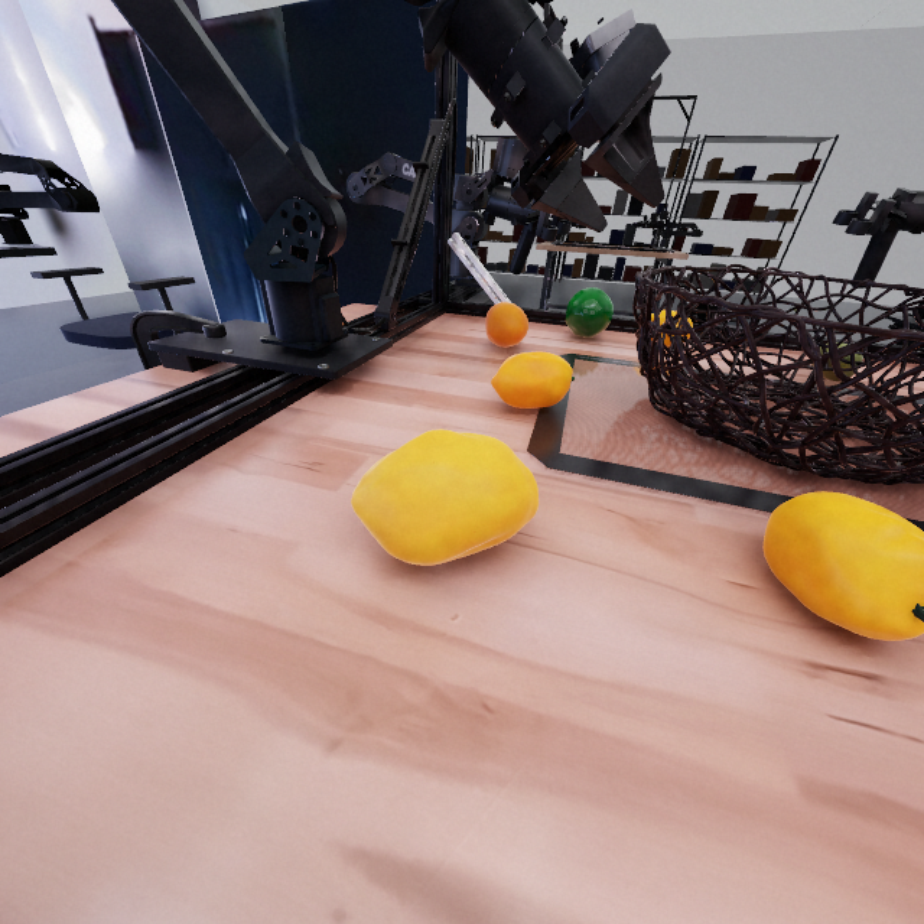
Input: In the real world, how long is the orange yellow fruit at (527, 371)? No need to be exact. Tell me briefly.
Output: Roughly 7 centimeters.
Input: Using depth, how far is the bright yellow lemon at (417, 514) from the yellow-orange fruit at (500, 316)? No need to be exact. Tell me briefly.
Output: Somewhere around 40 centimeters.
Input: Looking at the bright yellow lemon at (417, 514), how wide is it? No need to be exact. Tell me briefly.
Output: 7 centimeters or so.
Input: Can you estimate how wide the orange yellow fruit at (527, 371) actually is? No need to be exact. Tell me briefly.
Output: Just about 5 centimeters.
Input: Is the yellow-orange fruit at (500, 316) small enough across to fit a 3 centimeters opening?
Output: No
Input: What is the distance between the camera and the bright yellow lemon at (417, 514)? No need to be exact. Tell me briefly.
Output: About 16 centimeters from the camera.
